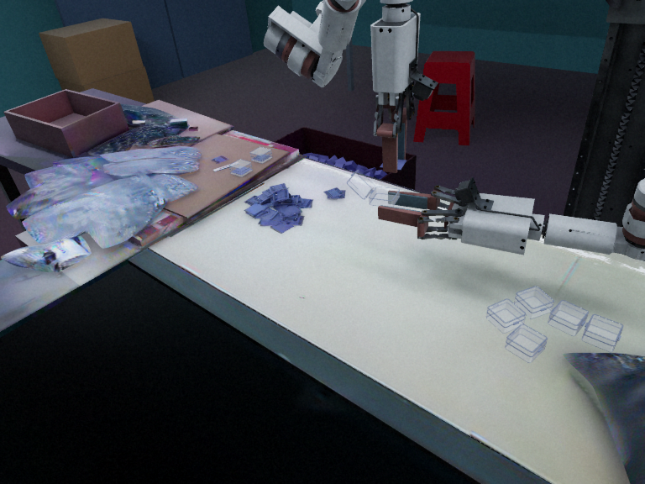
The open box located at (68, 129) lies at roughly 117.4 cm from the camera.
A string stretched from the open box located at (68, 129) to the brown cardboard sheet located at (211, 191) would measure 45.5 cm.
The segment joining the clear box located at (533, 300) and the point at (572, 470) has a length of 23.4 cm.
